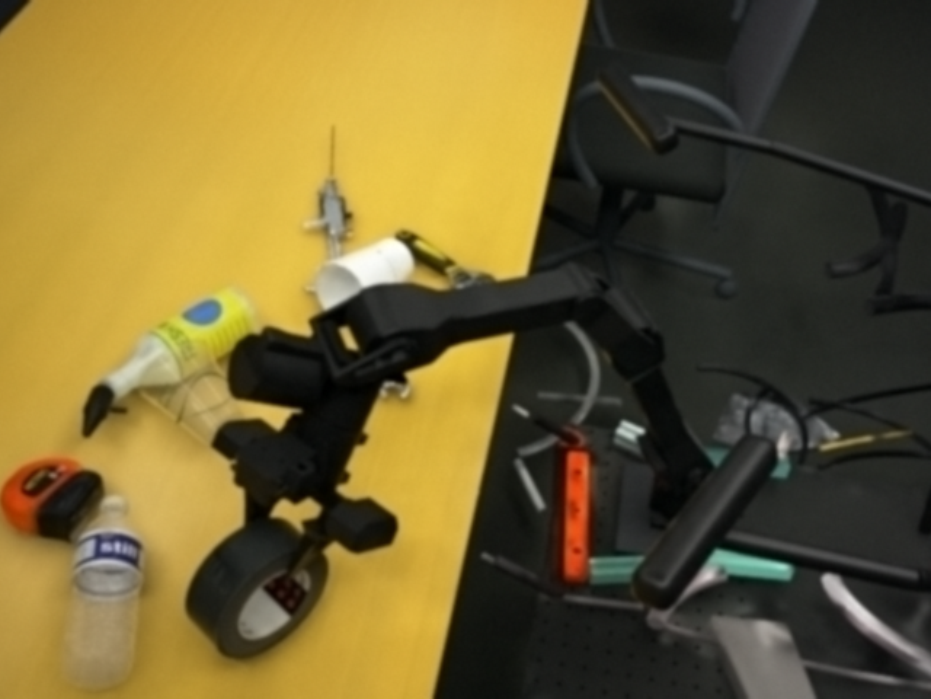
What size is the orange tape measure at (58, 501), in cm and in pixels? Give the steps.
Actual size ~ 8.8 cm
Edges: (11, 476), (90, 518)
Apparent size = sqrt((90 - 11)**2 + (518 - 476)**2) = 89 px
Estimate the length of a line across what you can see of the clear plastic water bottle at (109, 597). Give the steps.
Actual size ~ 6.0 cm
Edges: (71, 593), (139, 601)
Apparent size = sqrt((139 - 71)**2 + (601 - 593)**2) = 68 px
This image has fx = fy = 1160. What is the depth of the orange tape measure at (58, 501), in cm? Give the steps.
Depth = focal length * actual size / apparent size = 1160 * 8.8 / 89 = 114.7 cm
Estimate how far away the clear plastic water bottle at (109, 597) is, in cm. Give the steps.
Depth = focal length * actual size / apparent size = 1160 * 6.0 / 68 = 102.4 cm
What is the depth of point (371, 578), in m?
1.174
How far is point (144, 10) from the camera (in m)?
1.907
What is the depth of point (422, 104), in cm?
180.6
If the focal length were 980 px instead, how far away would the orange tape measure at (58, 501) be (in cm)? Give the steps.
Depth = focal length * actual size / apparent size = 980 * 8.8 / 89 = 96.9 cm
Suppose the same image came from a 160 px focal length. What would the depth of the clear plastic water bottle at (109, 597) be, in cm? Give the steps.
Depth = focal length * actual size / apparent size = 160 * 6.0 / 68 = 14.1 cm
